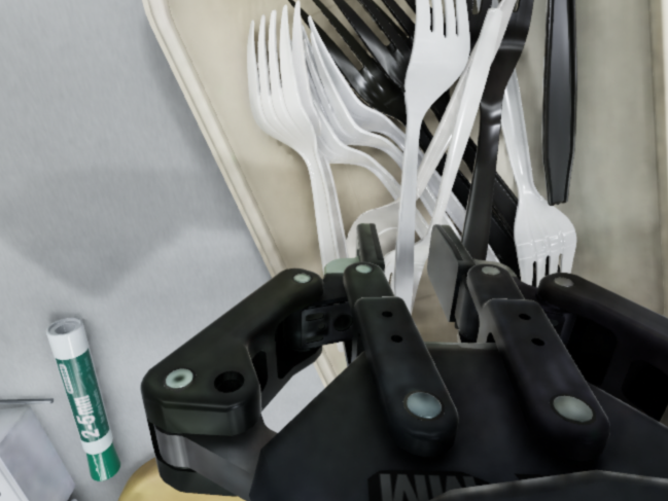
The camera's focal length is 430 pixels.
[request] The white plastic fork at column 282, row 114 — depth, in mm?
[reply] 160 mm.
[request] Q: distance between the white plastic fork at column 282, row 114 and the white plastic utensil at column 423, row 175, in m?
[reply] 0.065 m.
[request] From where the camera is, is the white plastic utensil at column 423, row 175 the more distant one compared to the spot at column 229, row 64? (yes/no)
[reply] Yes.
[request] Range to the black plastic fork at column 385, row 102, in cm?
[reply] 17.2 cm.
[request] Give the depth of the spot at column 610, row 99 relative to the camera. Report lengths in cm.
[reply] 16.3 cm.
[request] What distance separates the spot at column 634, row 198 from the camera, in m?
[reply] 0.174 m.
